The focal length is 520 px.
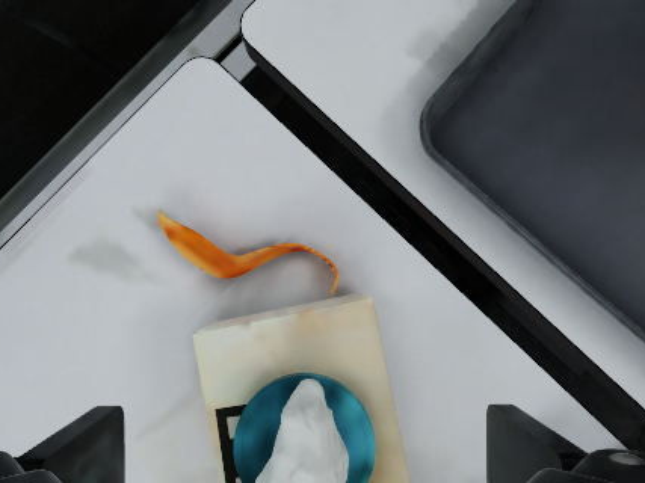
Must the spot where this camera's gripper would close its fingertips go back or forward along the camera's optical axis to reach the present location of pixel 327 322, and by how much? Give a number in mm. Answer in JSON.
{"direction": "forward", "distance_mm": 137}

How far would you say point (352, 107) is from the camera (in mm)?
332

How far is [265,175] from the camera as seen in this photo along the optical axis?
1.111 feet

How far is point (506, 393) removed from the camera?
332 mm

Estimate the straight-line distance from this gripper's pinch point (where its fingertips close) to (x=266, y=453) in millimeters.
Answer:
139

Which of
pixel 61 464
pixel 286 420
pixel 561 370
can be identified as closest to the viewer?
pixel 61 464

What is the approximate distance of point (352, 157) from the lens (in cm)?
109.7

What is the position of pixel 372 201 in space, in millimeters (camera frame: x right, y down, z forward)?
(105, -84, 1092)

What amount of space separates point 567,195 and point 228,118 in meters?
0.222

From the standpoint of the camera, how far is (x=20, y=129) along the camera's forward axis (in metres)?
1.095

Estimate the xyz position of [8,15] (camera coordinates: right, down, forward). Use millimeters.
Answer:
(-679, -488, 1108)

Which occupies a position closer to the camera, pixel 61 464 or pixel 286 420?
pixel 61 464

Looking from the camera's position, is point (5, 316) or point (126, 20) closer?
point (5, 316)

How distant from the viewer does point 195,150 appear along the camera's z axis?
0.339 metres

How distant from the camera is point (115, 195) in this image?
0.337 metres

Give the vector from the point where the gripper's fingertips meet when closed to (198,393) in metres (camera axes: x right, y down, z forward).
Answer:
(-0.075, 0.048, 0.195)

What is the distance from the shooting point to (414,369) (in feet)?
1.091

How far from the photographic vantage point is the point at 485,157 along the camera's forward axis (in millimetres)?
328

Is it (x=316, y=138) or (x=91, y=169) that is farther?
(x=316, y=138)

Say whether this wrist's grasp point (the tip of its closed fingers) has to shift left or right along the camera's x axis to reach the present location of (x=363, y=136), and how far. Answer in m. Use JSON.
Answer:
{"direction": "right", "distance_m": 0.031}

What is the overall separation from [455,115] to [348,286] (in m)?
0.128

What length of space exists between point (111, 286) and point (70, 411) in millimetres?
84

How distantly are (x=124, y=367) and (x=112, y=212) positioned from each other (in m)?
0.101

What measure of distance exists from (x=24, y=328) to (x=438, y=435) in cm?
27.5

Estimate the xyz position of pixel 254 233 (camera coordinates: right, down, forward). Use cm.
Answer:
(-4.4, -0.5, 33.7)

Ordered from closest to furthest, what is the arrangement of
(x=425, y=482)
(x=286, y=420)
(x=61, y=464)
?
1. (x=61, y=464)
2. (x=286, y=420)
3. (x=425, y=482)

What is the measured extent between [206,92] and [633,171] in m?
0.278
